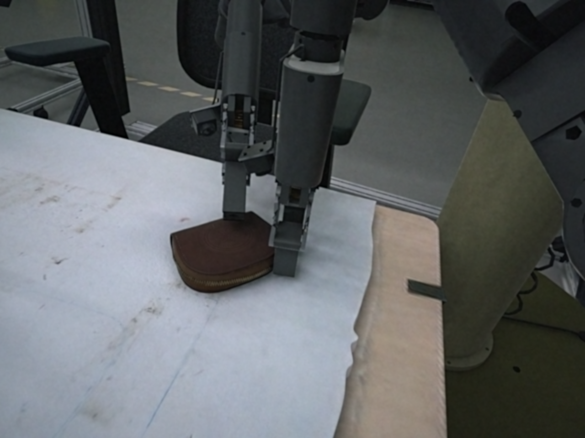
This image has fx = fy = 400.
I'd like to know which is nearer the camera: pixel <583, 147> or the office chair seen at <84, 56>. Of pixel <583, 147> and the office chair seen at <84, 56>, the lower depth value goes to pixel <583, 147>.
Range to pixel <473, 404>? Pixel <473, 404> appears at a camera distance of 642 millimeters.
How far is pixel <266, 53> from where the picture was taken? Judging by eye, pixel <266, 53> is 1101 millimeters from the camera.
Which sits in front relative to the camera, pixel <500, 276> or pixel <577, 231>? Pixel <500, 276> and pixel <577, 231> differ in depth, and the closer of them is pixel <577, 231>.
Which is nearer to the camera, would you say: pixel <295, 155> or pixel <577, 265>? The nearer to the camera, of pixel <295, 155> and pixel <577, 265>, is pixel <577, 265>.
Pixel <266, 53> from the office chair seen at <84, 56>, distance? The vector from pixel <266, 53> to the office chair seen at <84, 56> has a length of 471 millimeters.
